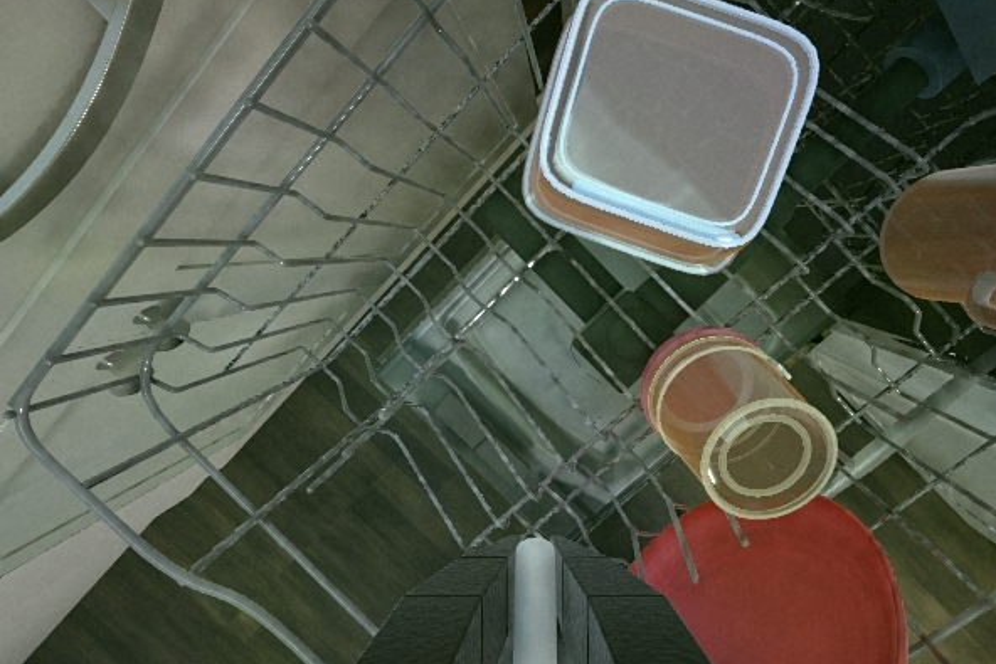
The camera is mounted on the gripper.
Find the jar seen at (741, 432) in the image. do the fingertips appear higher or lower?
lower

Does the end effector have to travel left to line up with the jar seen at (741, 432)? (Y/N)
N

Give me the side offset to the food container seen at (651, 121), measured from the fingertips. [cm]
right: 4.8 centimetres

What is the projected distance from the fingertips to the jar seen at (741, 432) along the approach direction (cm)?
7.7 centimetres

